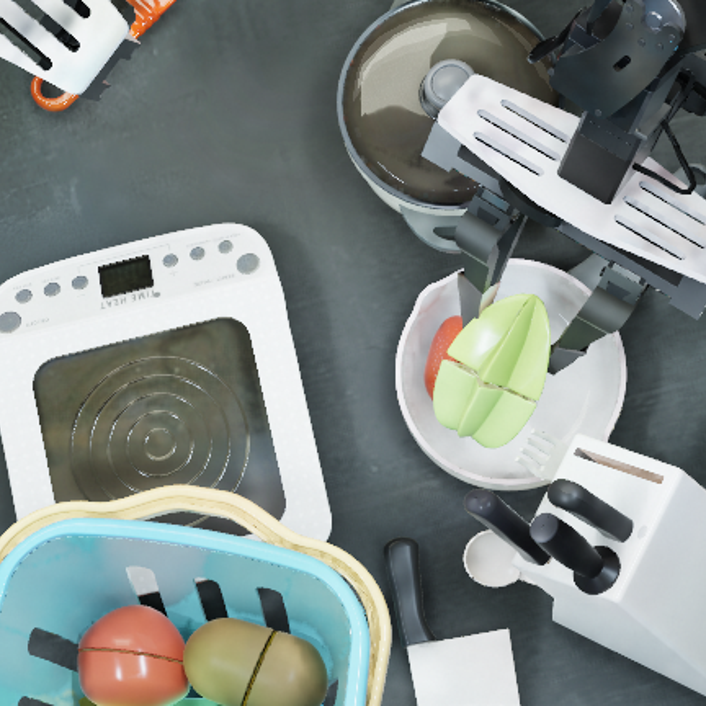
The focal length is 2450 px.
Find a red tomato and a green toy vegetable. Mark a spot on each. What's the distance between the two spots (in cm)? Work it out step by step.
Red tomato: at (136, 636), depth ≈ 117.8 cm
Green toy vegetable: at (525, 342), depth ≈ 118.2 cm
Offset in the image plane ≈ 23.4 cm
Depth offset = 118.2 − 117.8 = 0.4 cm
Total distance = √(offset in the image plane² + depth offset²) = √(23.4² + 0.4²) = 23.4 cm
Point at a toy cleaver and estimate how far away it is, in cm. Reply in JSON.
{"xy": [458, 680], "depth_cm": 122.2}
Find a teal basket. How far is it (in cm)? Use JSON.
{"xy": [62, 566], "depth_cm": 114.9}
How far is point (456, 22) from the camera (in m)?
1.24
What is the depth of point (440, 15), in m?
1.25
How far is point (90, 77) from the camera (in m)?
1.14
